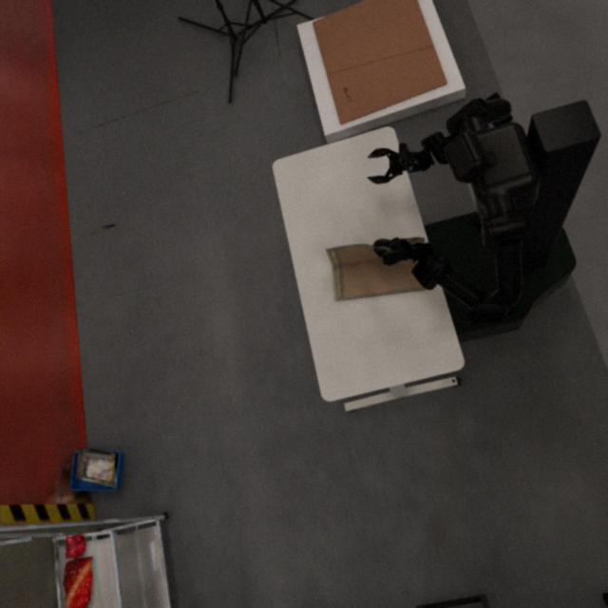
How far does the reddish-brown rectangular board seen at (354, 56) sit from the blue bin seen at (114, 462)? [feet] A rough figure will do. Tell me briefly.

My estimate is 9ft.

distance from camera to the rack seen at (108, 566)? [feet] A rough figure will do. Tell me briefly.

It's about 9ft away.

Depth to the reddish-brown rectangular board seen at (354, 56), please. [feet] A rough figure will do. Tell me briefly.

Roughly 13ft.

